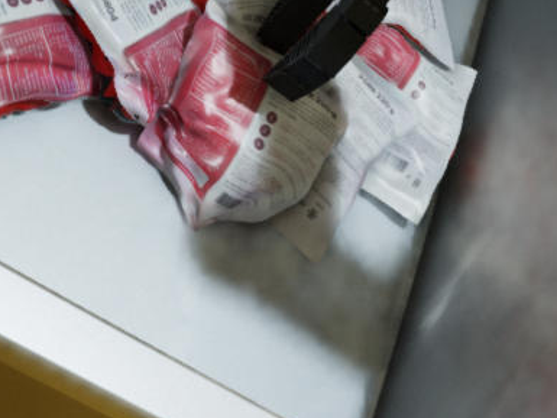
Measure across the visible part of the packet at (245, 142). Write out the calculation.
Actual size ≈ 12.5 cm
Endpoints: (172, 92), (309, 187)
Size in the image = √((309 - 172)² + (187 - 92)²) = 167 px
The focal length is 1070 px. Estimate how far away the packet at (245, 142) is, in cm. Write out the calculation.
Depth = focal length × actual size / size in the image = 1070 × 12.5 / 167 = 80.1 cm
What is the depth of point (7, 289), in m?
0.398
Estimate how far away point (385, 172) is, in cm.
86.3
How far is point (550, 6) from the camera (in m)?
0.953
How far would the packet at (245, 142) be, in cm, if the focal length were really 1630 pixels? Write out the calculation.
Depth = focal length × actual size / size in the image = 1630 × 12.5 / 167 = 122.0 cm
